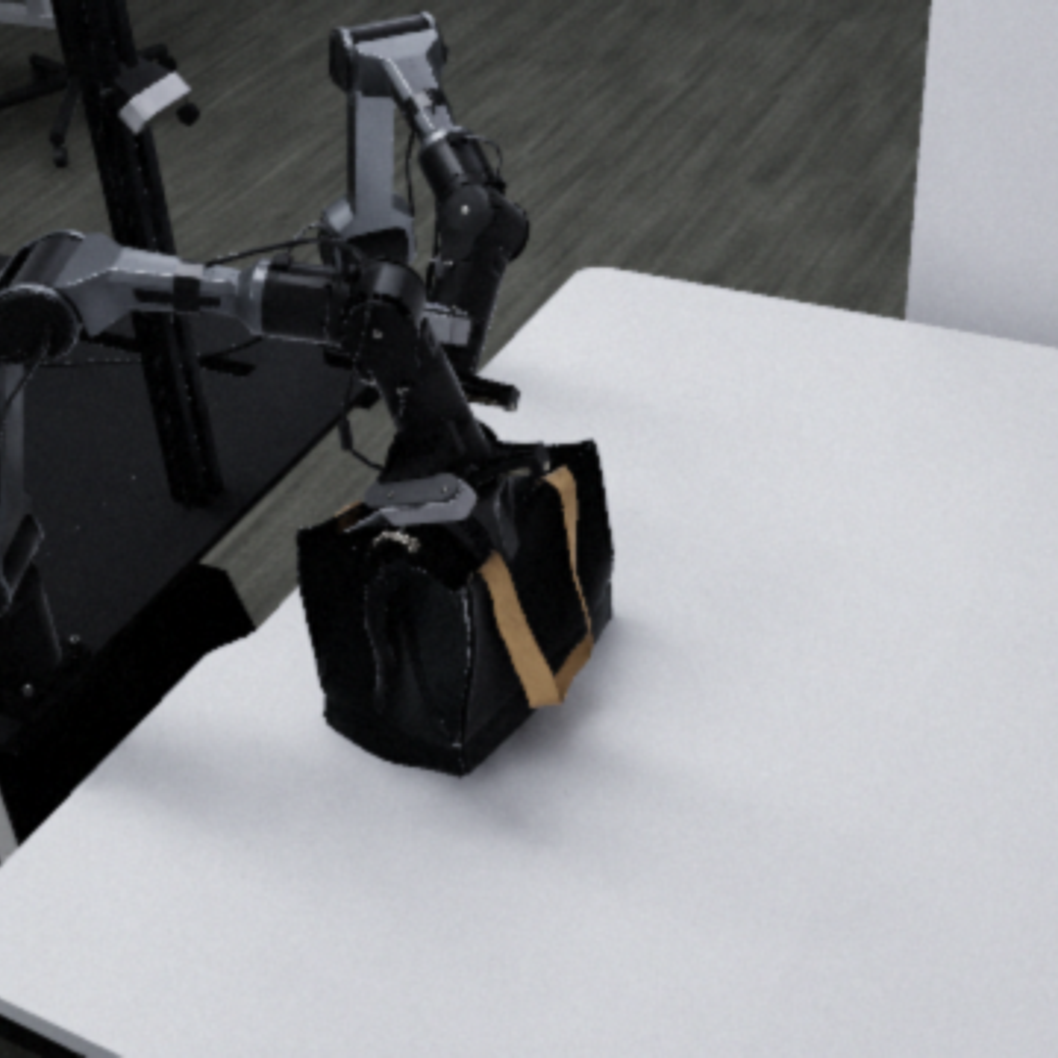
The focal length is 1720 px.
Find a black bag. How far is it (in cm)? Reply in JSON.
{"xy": [530, 639], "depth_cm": 137.9}
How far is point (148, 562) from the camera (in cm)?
168.1
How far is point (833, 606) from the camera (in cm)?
155.2
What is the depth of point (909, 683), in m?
1.462
